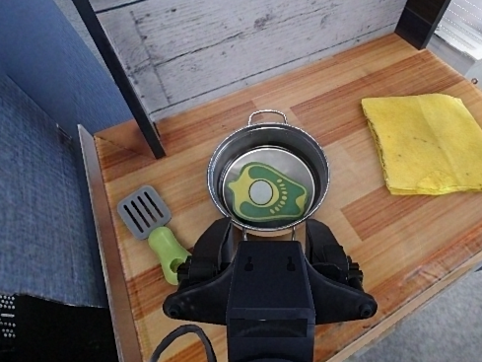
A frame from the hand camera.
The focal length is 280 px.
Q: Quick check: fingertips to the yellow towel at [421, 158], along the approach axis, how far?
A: The remaining forward travel before the fingers are even with the yellow towel at [421, 158] is 0.077 meters.
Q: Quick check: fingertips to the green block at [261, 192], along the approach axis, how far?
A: The remaining forward travel before the fingers are even with the green block at [261, 192] is 0.035 meters.
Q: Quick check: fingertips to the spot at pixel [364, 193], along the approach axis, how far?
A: The remaining forward travel before the fingers are even with the spot at pixel [364, 193] is 0.056 meters.
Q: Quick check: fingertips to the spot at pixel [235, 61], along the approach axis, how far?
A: The remaining forward travel before the fingers are even with the spot at pixel [235, 61] is 0.127 meters.
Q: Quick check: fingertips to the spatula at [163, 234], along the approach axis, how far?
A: The remaining forward travel before the fingers are even with the spatula at [163, 234] is 0.017 meters.
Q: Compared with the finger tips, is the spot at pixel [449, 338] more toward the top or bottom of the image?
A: The spot at pixel [449, 338] is closer to the bottom edge than the finger tips.
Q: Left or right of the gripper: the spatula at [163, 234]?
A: With respect to the fingers, the spatula at [163, 234] is located on the left.
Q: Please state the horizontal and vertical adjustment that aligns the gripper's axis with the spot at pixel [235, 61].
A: In gripper coordinates, pointing the fingers straight at the spot at pixel [235, 61] calls for a shift of 0.034 meters left and 0.121 meters up.
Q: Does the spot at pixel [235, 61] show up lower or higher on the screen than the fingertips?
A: The spot at pixel [235, 61] is higher in the photo.
